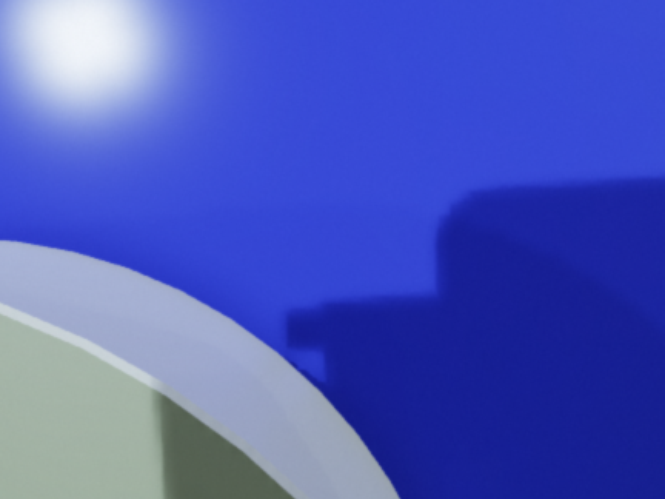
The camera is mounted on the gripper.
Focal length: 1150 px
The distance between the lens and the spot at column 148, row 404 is 7.0 cm.
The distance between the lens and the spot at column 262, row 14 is 11.7 cm.
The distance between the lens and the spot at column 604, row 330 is 11.9 cm.
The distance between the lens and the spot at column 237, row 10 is 11.7 cm.
